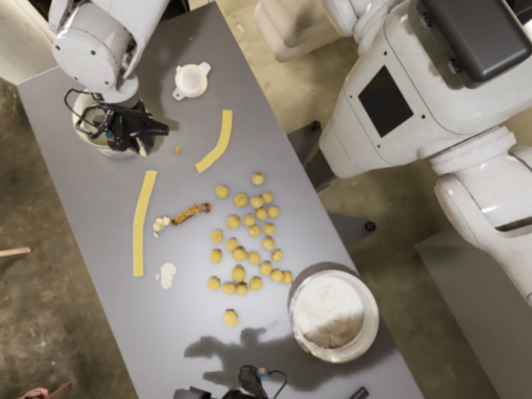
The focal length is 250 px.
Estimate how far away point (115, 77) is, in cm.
35.4
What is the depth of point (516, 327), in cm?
117.6
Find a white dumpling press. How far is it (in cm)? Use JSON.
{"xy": [192, 78], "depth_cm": 72.2}
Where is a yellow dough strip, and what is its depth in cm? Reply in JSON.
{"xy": [223, 134], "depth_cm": 70.4}
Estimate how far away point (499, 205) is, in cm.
32.8
